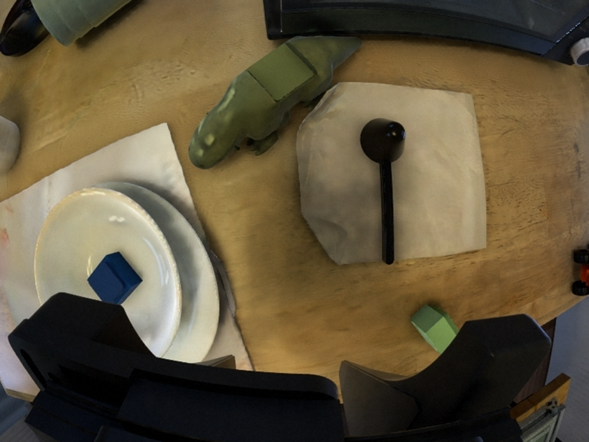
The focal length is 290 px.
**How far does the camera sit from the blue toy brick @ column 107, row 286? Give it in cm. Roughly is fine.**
about 18 cm

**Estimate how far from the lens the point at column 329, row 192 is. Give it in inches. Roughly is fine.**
about 8 in

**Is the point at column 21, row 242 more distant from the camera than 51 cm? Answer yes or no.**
no

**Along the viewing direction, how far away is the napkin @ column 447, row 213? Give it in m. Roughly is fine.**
about 0.22 m

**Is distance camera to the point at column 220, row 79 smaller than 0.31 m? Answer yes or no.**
yes

